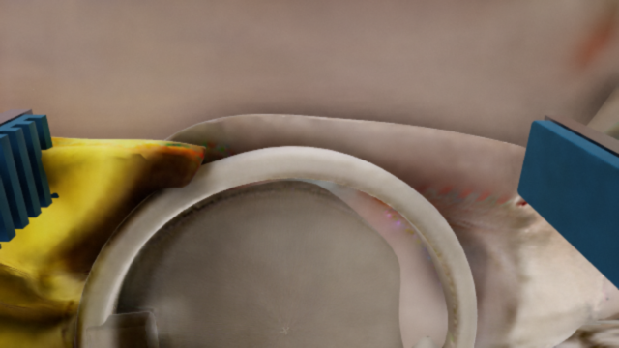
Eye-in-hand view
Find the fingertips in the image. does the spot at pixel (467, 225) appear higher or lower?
Lower
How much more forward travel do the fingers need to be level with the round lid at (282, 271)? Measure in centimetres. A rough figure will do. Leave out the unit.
1
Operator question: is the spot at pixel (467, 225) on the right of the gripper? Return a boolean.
True
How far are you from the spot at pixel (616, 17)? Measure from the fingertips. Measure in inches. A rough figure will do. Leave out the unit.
3
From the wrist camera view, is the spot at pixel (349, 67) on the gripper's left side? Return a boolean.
False
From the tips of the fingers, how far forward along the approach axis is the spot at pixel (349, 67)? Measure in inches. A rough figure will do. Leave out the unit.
1
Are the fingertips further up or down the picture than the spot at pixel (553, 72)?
Down
